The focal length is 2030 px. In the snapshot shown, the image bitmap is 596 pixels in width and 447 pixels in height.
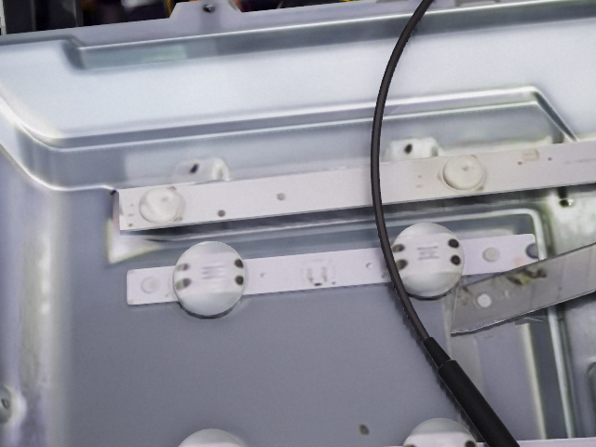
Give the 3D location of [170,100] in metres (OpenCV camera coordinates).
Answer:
(-0.045, -0.044, 0.719)

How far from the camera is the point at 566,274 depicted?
677 millimetres

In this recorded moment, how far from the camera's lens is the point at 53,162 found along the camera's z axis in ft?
2.36

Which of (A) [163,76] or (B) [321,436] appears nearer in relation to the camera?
(B) [321,436]

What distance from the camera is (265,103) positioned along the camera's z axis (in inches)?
28.27

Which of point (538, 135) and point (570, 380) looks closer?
point (570, 380)

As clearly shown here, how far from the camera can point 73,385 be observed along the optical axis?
672 millimetres

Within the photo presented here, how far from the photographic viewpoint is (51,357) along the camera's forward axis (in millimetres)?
678

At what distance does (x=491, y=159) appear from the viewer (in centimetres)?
70.8

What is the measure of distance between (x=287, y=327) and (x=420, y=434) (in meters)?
0.06

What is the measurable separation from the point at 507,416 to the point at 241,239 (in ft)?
0.39

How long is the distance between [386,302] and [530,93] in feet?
0.31

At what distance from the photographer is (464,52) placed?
28.18 inches

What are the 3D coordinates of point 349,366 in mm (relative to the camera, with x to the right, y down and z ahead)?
(17, 47, 668)

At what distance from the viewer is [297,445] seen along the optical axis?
0.65 m

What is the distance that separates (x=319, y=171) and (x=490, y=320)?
86 millimetres
